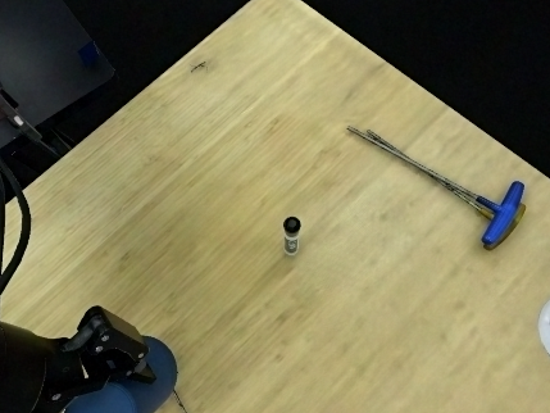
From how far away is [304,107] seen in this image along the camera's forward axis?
0.571 meters

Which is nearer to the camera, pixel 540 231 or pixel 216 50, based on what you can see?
pixel 540 231

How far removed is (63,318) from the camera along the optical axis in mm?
481

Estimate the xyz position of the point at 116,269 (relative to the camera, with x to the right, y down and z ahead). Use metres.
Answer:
(-0.220, 0.088, 0.500)

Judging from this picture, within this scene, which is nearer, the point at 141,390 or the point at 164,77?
the point at 141,390

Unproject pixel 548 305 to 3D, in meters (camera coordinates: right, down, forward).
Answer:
(0.332, 0.122, 0.467)

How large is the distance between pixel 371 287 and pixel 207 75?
0.407 metres

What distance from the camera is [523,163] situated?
529 millimetres

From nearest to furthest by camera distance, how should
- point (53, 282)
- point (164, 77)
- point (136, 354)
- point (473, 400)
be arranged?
1. point (136, 354)
2. point (473, 400)
3. point (53, 282)
4. point (164, 77)

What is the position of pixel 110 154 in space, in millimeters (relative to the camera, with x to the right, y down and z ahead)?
(-251, -79, 558)

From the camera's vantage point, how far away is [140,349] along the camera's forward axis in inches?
11.30

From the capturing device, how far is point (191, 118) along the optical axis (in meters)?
0.572

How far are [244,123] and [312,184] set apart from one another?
0.141m

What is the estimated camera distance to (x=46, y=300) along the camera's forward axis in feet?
1.606

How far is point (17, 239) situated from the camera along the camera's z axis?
0.519m

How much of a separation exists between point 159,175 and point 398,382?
421mm

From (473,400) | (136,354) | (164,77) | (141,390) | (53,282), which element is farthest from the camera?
(164,77)

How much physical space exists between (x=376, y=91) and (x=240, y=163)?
0.232 meters

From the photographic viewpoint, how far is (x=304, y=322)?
1.543ft

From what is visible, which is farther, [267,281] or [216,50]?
[216,50]

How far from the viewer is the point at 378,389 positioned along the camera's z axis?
443 millimetres

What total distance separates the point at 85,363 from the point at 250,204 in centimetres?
29.5

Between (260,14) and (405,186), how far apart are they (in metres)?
0.371
